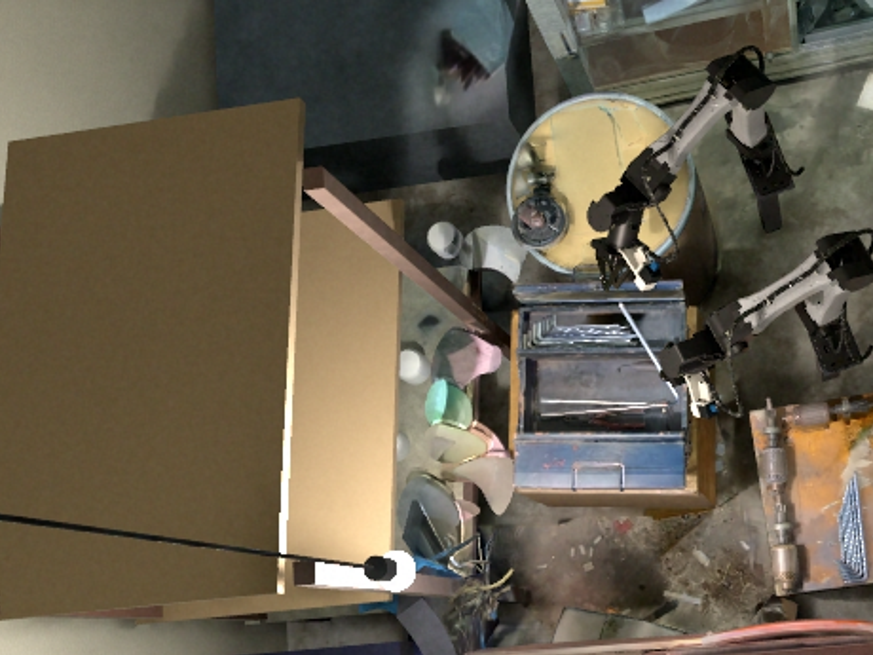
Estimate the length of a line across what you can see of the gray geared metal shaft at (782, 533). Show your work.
Actual span ~ 20.8 cm
Edge pixels: (778, 493), (788, 594)
Apparent span = sqrt((788 - 778)**2 + (594 - 493)**2) = 101 px
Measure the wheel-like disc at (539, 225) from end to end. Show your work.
Actual span ~ 12.6 cm
Edge pixels: (539, 193), (539, 252)
Apparent span = 252 - 193 = 59 px
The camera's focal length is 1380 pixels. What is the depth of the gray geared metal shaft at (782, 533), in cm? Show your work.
Distance = focal length * actual span / apparent span = 1380 * 20.8 / 101 = 284.2 cm
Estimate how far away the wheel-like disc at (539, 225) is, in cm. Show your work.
Distance = focal length * actual span / apparent span = 1380 * 12.6 / 59 = 294.7 cm
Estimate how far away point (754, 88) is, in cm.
248.1
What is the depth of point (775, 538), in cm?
291.6
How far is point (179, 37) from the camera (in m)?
3.249
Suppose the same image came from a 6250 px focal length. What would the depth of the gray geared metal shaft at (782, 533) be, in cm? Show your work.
Distance = focal length * actual span / apparent span = 6250 * 20.8 / 101 = 1287.1 cm
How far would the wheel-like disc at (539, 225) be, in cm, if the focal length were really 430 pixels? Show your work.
Distance = focal length * actual span / apparent span = 430 * 12.6 / 59 = 91.8 cm
